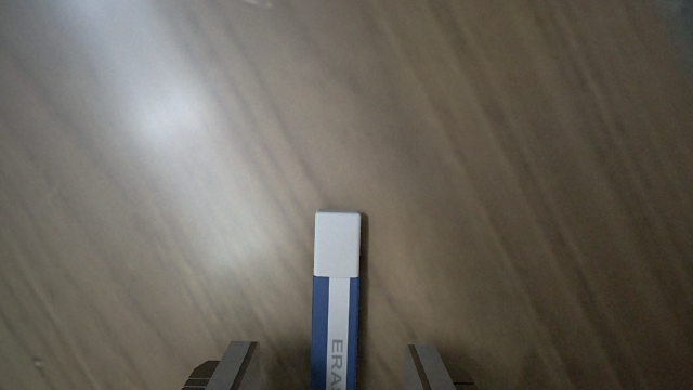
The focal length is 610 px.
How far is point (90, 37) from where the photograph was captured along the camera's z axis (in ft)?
0.522

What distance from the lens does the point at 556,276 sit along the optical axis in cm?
16.9

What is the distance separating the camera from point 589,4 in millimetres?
160

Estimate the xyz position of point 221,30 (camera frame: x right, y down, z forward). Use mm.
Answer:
(-33, -43, 159)

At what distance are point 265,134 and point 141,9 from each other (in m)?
0.045

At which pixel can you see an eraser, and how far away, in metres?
(343, 232), 0.159 metres

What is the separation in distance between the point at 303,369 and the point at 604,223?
0.304 feet

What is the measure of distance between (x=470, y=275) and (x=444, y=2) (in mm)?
74

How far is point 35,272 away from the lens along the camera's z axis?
0.548ft

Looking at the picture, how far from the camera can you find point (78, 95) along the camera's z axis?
0.161m

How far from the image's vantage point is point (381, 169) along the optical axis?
6.48 inches

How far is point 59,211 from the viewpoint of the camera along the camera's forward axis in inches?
6.49

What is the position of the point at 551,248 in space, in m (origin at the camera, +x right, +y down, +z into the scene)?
(0.057, 0.015, 0.168)

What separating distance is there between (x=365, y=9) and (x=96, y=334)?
11.5 centimetres

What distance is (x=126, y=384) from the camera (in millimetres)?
171
